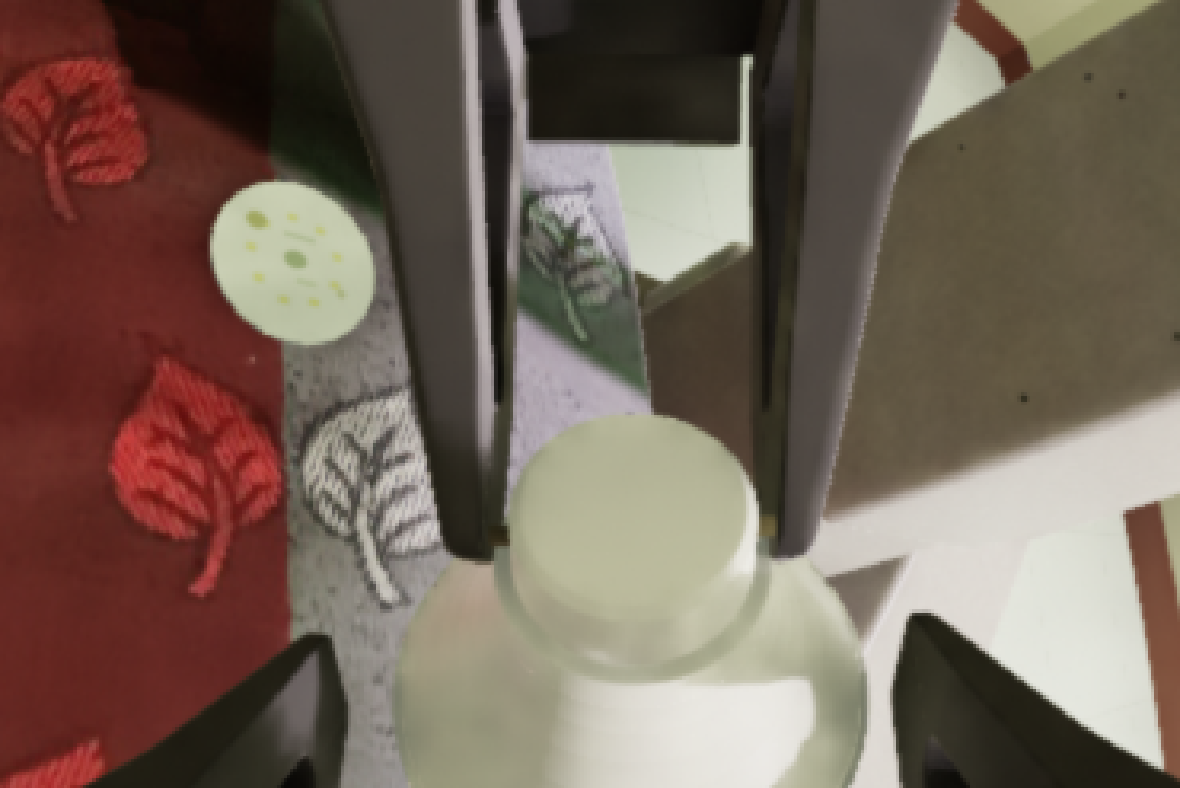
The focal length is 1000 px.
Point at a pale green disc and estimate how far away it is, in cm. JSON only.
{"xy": [272, 244], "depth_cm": 29.3}
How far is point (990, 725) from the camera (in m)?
0.08
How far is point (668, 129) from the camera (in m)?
0.19
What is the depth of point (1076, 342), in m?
0.40
